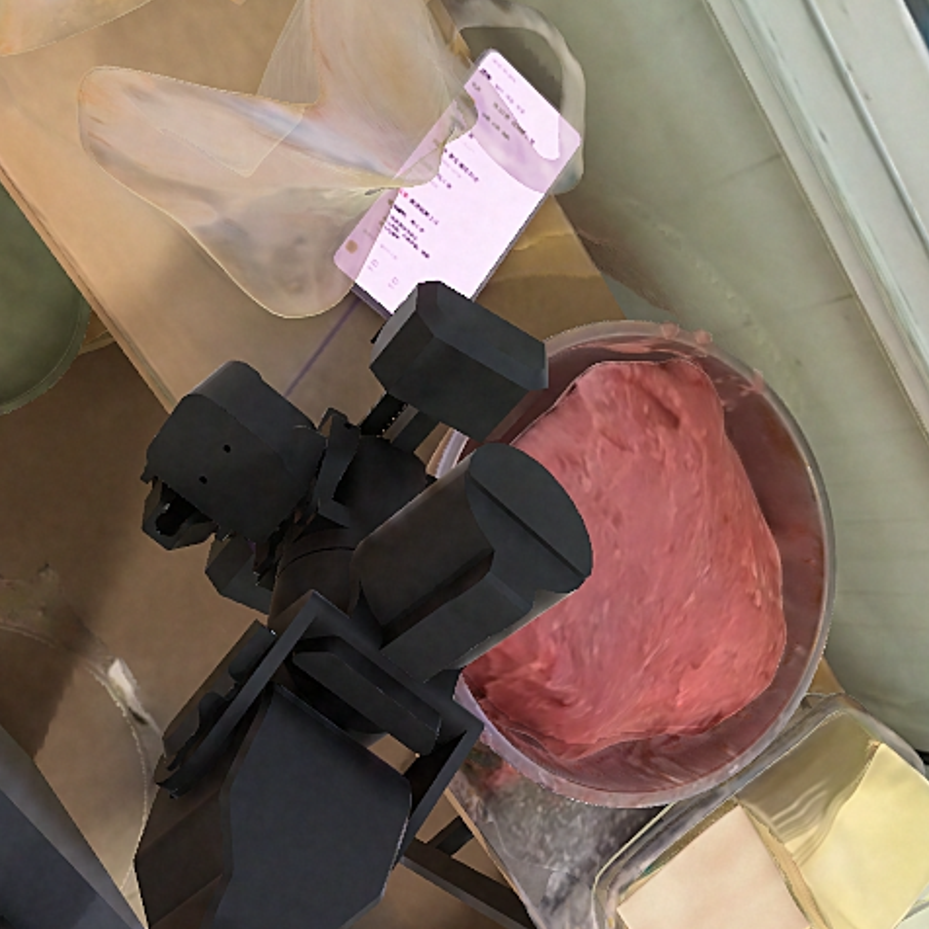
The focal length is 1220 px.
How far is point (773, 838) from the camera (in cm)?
68.1
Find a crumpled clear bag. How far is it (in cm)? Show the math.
Position in the image: (391, 84)
Endpoints: (162, 211), (549, 20)
Apparent size = sqrt((549 - 162)**2 + (211 - 20)**2) = 432 px
True size ~ 20.0 cm
Depth = focal length * true size / apparent size = 1220 * 20.0 / 432 = 56.5 cm
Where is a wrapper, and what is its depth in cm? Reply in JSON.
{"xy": [693, 920], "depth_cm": 68.9}
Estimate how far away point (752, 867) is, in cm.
70.3
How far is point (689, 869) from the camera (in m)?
0.686
